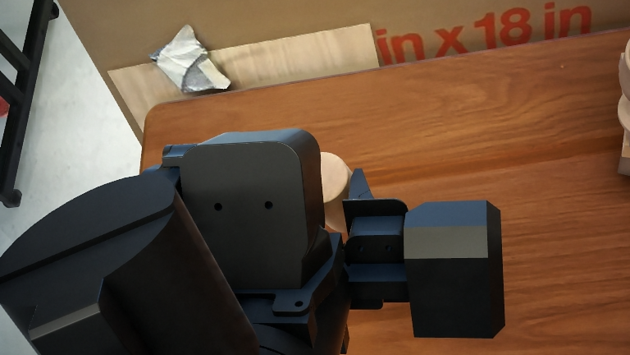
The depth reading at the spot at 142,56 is 58.6 cm.
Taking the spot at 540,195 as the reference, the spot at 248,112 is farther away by 8.9 cm.
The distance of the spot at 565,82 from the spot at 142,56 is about 32.4 cm.
